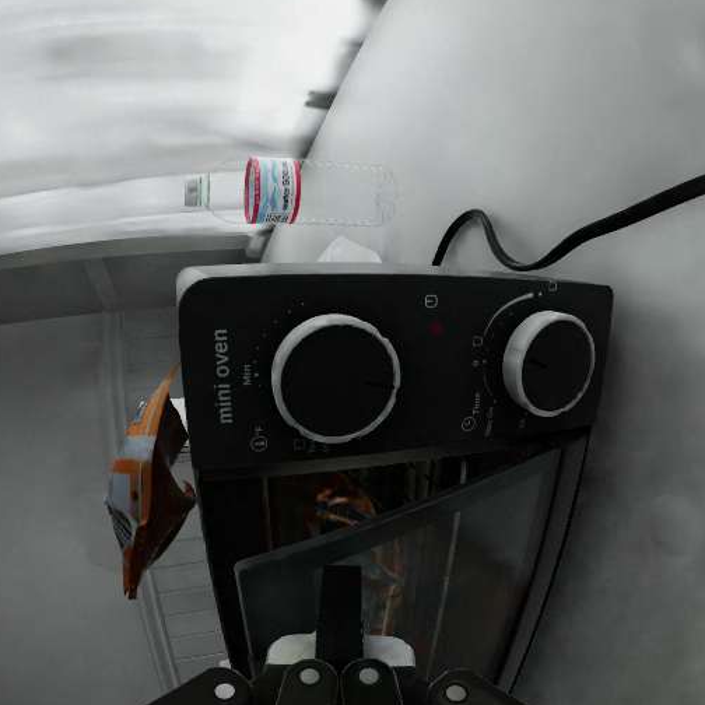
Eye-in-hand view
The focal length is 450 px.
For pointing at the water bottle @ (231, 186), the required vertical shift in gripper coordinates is up.
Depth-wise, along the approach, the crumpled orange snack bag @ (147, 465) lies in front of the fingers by 79 millimeters.
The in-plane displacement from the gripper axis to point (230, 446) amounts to 41 millimeters left and 30 millimeters up.
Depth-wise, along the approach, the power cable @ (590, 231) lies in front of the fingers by 71 millimeters.
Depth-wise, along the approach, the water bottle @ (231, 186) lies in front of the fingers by 268 millimeters.
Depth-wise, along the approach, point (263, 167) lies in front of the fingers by 281 millimeters.
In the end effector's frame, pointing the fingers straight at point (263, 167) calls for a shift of 70 millimeters left and 175 millimeters up.
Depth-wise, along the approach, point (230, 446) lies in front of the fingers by 39 millimeters.
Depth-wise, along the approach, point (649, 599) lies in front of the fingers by 39 millimeters.
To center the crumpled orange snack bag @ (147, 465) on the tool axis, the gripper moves 97 millimeters left and 1 millimeter up.
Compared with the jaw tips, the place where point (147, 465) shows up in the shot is higher.
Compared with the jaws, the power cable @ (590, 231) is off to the right.
